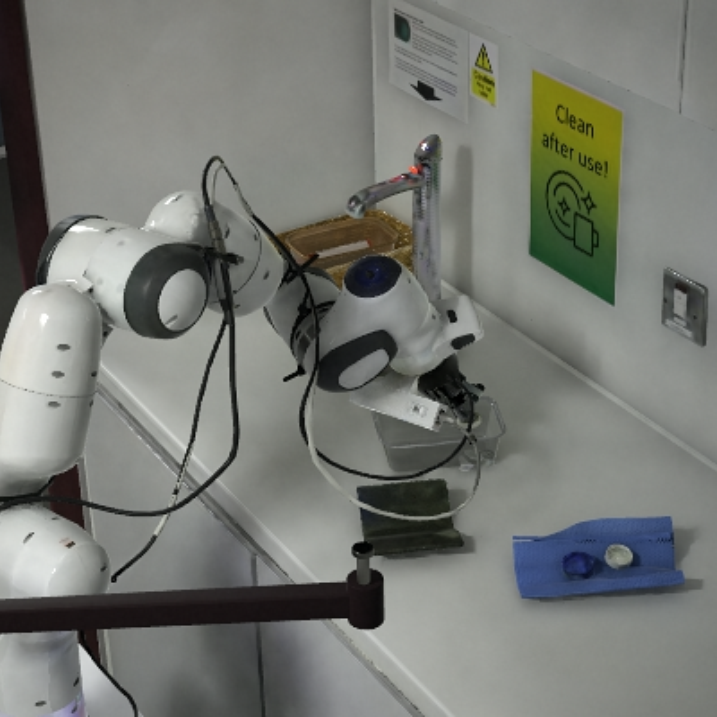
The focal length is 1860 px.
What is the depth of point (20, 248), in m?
3.007
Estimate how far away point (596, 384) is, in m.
2.671
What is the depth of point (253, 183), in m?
2.986
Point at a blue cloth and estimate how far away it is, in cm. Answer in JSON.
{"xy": [538, 574], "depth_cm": 226.7}
